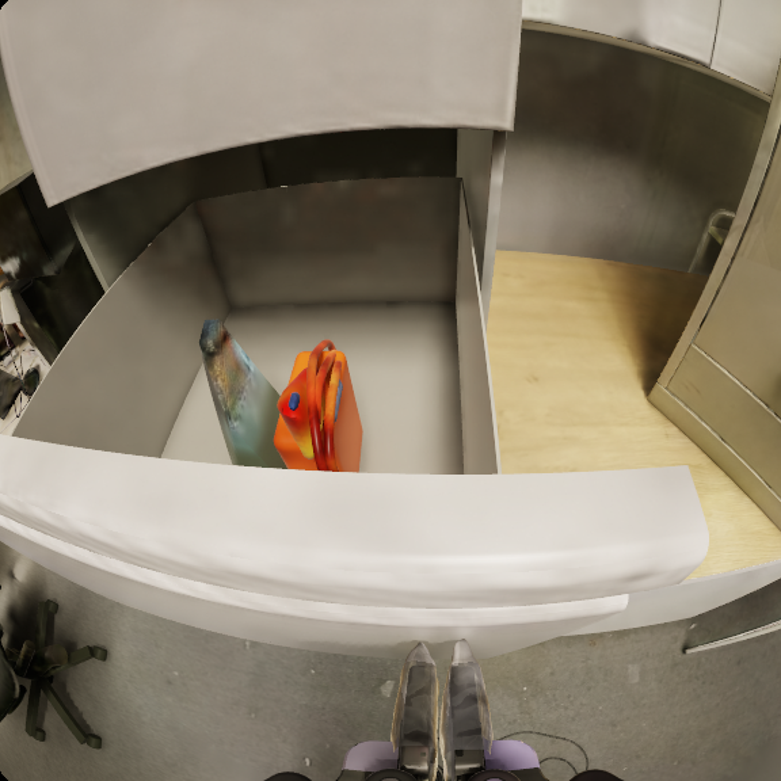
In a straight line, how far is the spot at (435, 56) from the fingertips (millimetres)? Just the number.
278

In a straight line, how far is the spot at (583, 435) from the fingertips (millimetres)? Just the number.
420

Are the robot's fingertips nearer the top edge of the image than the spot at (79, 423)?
no

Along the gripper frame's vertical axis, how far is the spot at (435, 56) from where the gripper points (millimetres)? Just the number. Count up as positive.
264

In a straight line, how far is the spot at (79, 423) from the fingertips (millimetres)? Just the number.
357

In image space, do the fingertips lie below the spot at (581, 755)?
no

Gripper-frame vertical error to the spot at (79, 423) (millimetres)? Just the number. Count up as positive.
43

